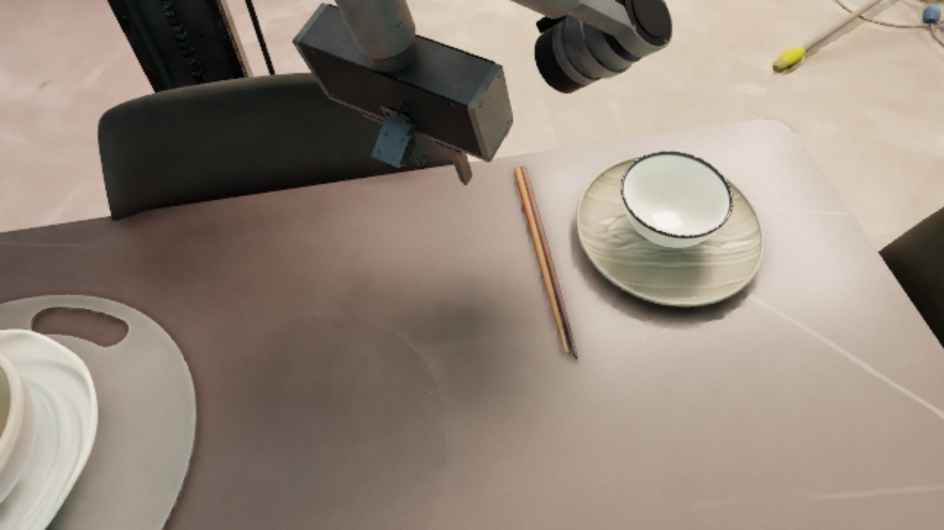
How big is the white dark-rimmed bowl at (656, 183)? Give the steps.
True size ≈ 11.3 cm
Opposite edges: (622, 199), (733, 199)
Size in pixels = 733 - 622 = 111 px
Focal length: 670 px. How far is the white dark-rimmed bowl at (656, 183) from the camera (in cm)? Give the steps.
Depth = focal length × true size / size in pixels = 670 × 11.3 / 111 = 68.2 cm
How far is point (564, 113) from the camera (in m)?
1.953
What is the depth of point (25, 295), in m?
0.669
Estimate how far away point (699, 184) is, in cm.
73.4
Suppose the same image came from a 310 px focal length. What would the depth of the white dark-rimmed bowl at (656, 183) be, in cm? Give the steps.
Depth = focal length × true size / size in pixels = 310 × 11.3 / 111 = 31.6 cm
